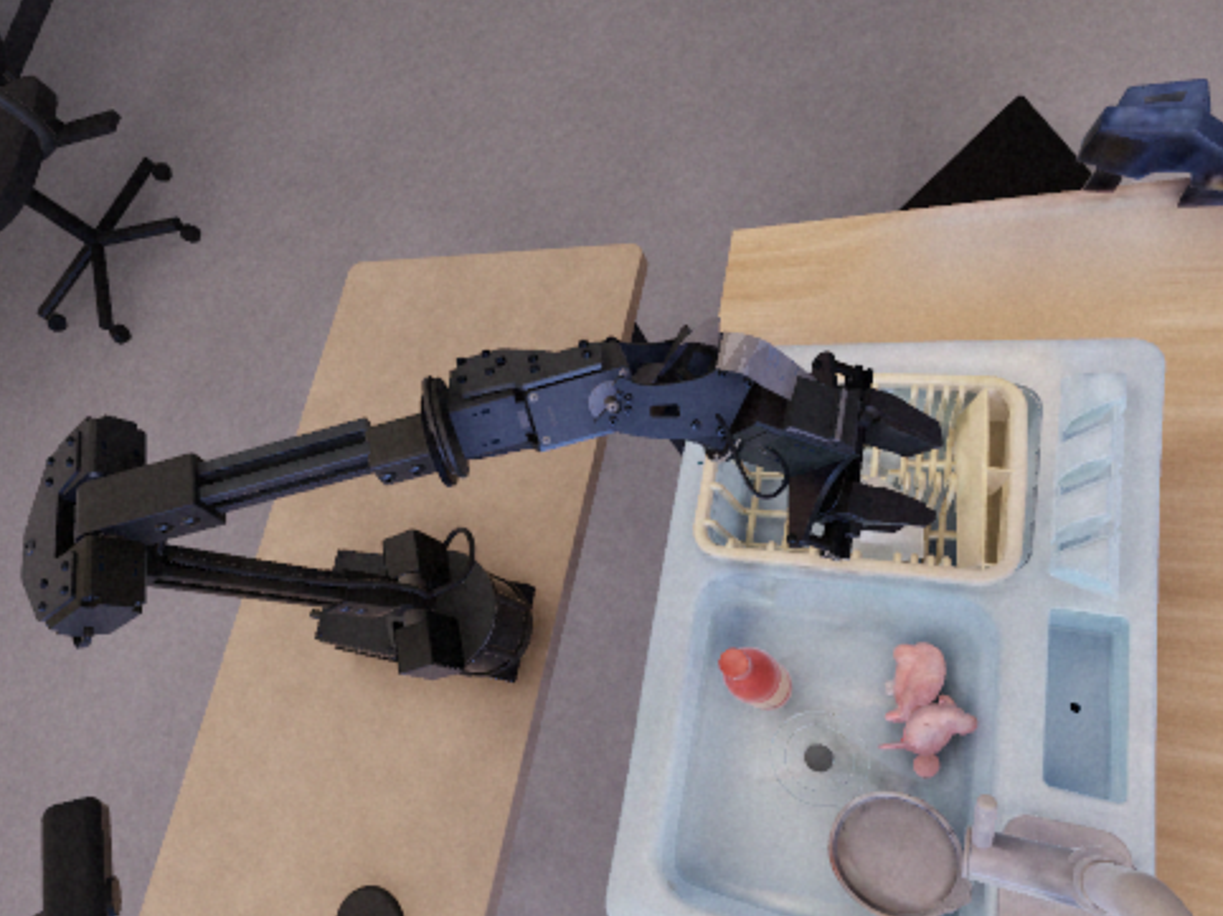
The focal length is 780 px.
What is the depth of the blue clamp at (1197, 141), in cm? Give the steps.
Real size ≈ 7.7 cm
Endpoints: (1187, 207), (1207, 84)
Apparent size = √((1207 - 1187)² + (207 - 84)²) = 125 px
Distance = focal length × real size / apparent size = 780 × 7.7 / 125 = 48.0 cm
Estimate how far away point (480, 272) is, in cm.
85.4
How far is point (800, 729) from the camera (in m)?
0.519
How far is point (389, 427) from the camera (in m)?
0.361
